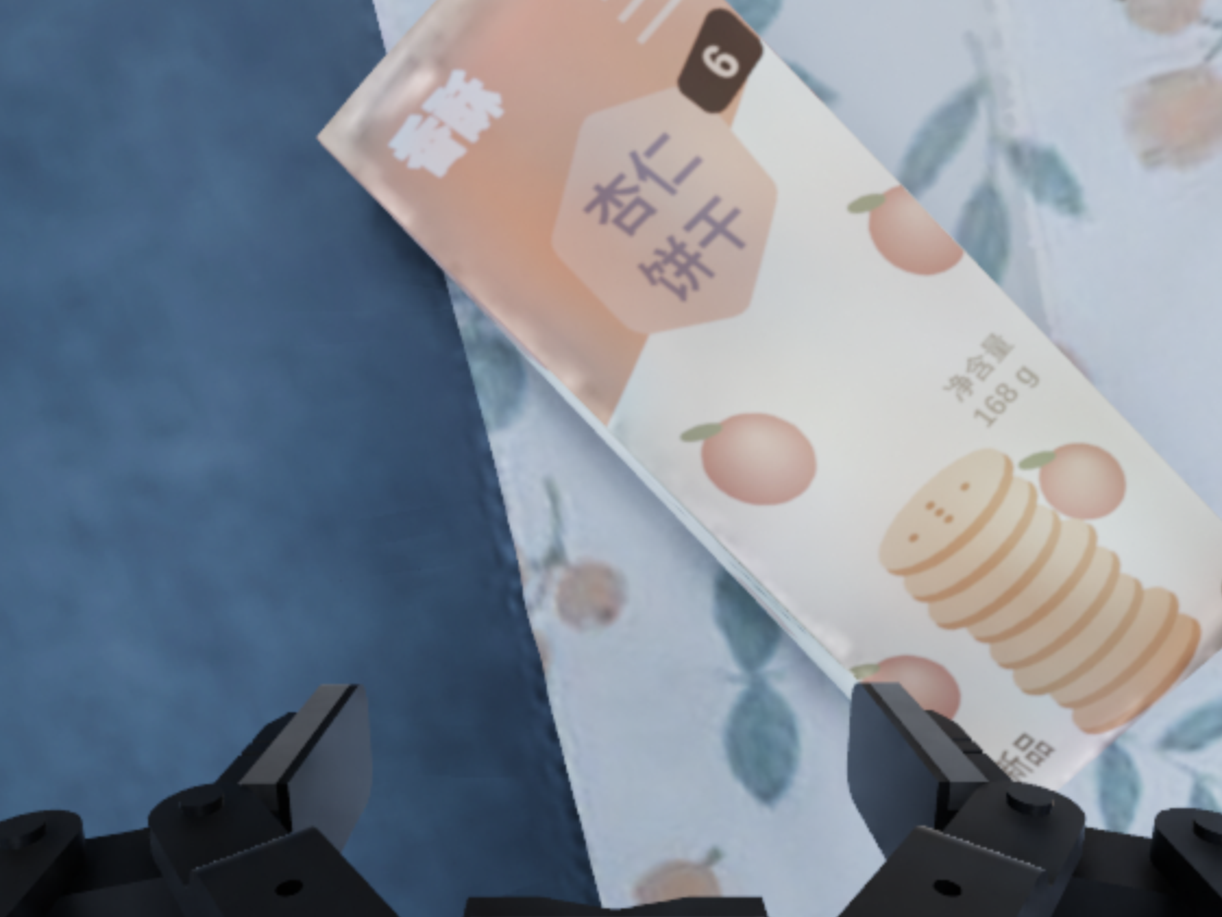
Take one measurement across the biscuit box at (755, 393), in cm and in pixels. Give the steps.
Actual span: about 9.0 cm
Edges: (653, 491), (936, 221)
Span in the image = sqrt((936 - 653)^2 + (491 - 221)^2) = 391 px
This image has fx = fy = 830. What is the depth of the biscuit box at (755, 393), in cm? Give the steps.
Distance = focal length * actual span / span in the image = 830 * 9.0 / 391 = 19.1 cm
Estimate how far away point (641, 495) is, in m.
0.25
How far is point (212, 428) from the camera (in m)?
0.26
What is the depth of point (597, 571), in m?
0.25
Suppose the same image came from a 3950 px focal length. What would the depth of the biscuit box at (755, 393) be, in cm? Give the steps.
Distance = focal length * actual span / span in the image = 3950 * 9.0 / 391 = 90.9 cm
